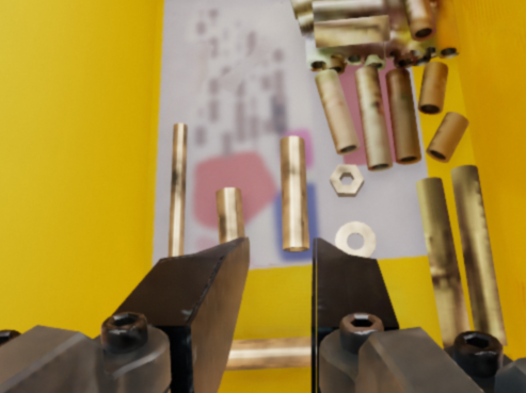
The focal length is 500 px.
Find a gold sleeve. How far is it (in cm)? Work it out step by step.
Pixel: (295, 231)
Edges: (291, 136), (296, 252)
Size in the image = √((296 − 291)² + (252 − 136)²) = 116 px
Physical size ≈ 3.8 cm
Depth = focal length × physical size ÷ size in the image = 500 × 3.8 ÷ 116 = 16.4 cm
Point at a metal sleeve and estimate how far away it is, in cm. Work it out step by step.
Pixel: (366, 101)
Edges: (365, 66), (381, 171)
Size in the image = √((381 − 365)² + (171 − 66)²) = 106 px
Physical size ≈ 3.7 cm
Depth = focal length × physical size ÷ size in the image = 500 × 3.7 ÷ 106 = 17.5 cm
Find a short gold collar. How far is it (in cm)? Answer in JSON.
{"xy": [226, 199], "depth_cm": 16.0}
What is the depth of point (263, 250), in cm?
16.2
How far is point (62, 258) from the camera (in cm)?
12.2
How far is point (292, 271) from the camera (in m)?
0.159
